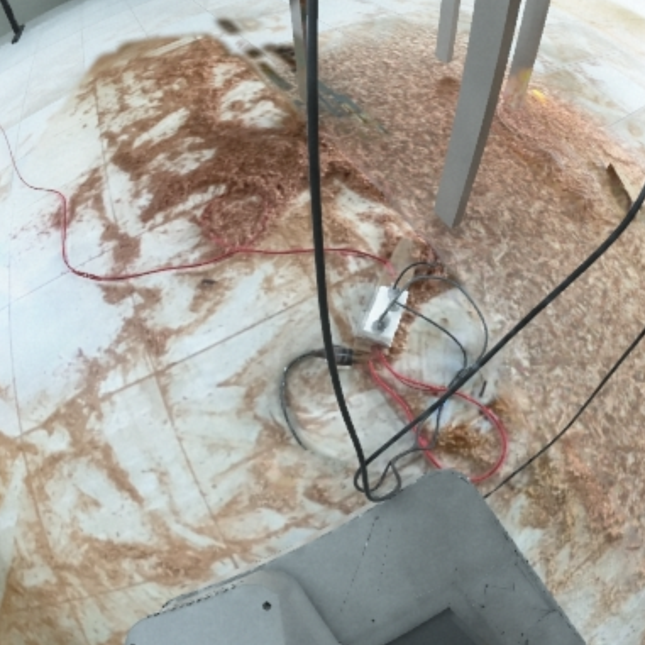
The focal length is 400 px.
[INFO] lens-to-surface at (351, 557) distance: 0.48 m
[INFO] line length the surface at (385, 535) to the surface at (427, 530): 0.06 m
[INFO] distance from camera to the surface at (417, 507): 0.50 m
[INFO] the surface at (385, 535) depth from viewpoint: 0.49 m
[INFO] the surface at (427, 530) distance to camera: 0.49 m
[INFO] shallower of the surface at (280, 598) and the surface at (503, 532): The surface at (280, 598)
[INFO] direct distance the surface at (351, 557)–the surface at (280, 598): 0.14 m
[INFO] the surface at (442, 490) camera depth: 0.51 m
